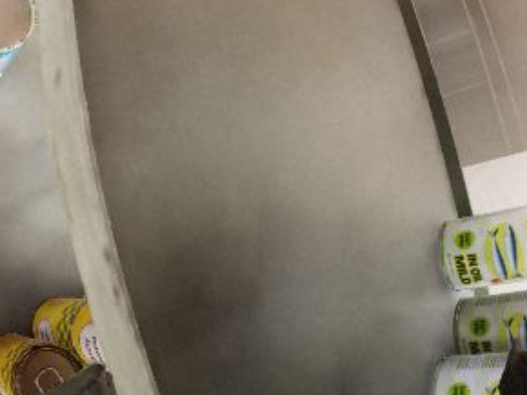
<question>Which direction, left or right, aligns the end effector with the surface at (184, 192)?</question>
<answer>left</answer>
<question>Looking down the gripper's axis, how far ahead of the tips is the surface at (184, 192)? [inches] Digits only.</question>
<answer>3.3</answer>
<question>vertical offset of the surface at (184, 192) from the tool axis in the gripper's own frame? [inches]</question>
<answer>up by 0.3</answer>
